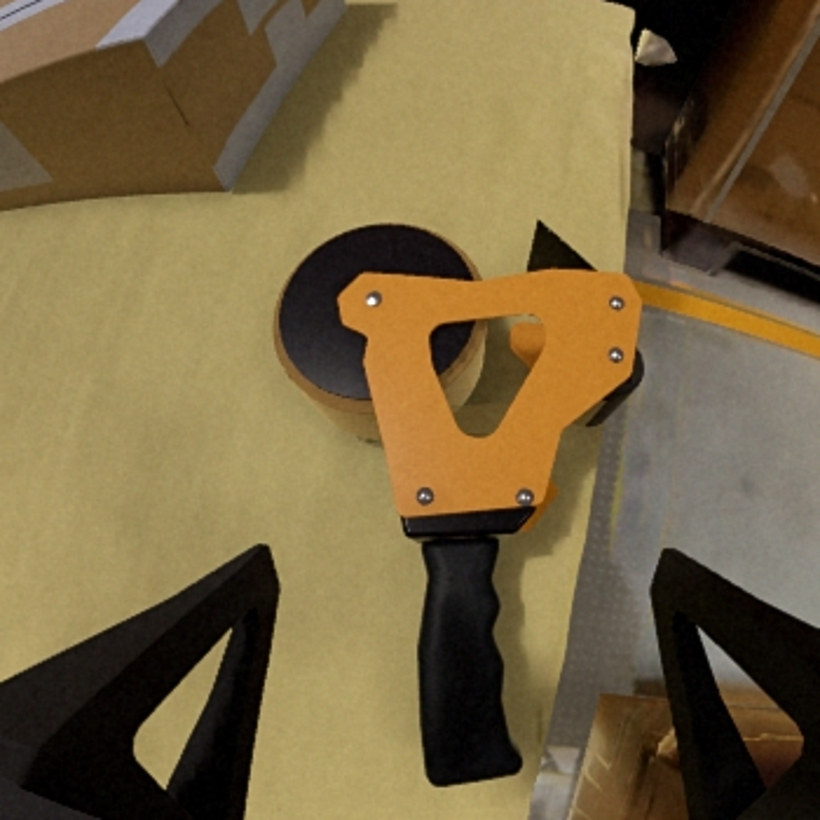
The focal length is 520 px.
1. Is the gripper's aim off the orange tape dispenser gun at x=364, y=308 by no more than 3 centimetres? Yes or no?
No.
2. how much further forward from fingertips to point x=113, y=123
No need to be exact. Spell it out.
Twenty-three centimetres.
3. Robot, is the brown cardboard box at x=151, y=45 under 70 centimetres from your finger tips? Yes or no?
Yes.
4. Is point x=113, y=123 sitting left or right of the fingertips?
Left.
